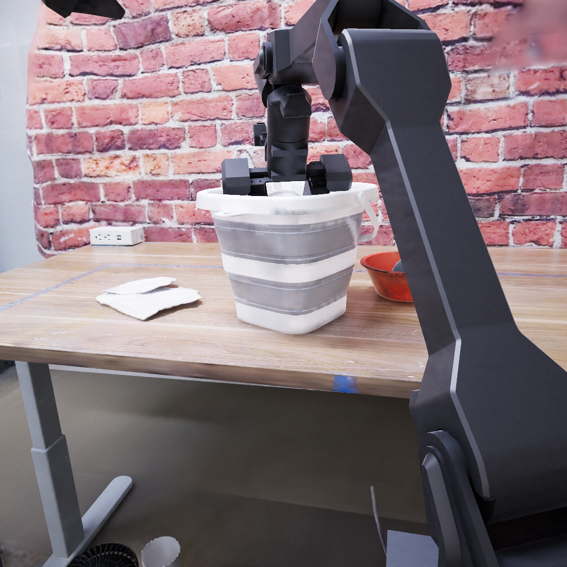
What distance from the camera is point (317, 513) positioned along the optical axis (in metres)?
1.497

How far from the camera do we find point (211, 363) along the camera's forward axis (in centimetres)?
60.3

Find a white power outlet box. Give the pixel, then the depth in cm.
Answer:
[120,239], 134.6 cm

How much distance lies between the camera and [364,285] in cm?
89.9

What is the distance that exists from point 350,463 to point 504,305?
5.286 feet

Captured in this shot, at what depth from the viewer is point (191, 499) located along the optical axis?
157.6 cm

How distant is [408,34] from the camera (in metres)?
0.320

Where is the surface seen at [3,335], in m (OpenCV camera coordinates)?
(-0.430, 0.079, 0.719)

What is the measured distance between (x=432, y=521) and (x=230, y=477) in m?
1.567

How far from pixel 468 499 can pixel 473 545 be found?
0.75 inches

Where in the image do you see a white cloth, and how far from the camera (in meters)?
[135,297], 0.852 meters

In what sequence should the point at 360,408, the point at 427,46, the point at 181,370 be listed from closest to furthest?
the point at 427,46 → the point at 181,370 → the point at 360,408

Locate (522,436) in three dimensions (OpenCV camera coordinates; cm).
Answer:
(11.2, 7.1, 21.9)

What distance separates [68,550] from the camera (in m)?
1.324

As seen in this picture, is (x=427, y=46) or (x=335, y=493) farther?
(x=335, y=493)

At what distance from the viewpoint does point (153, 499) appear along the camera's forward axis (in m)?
1.585

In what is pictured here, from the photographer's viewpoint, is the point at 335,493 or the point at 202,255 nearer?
the point at 202,255

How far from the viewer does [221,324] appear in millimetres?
729

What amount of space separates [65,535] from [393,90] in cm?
147.1
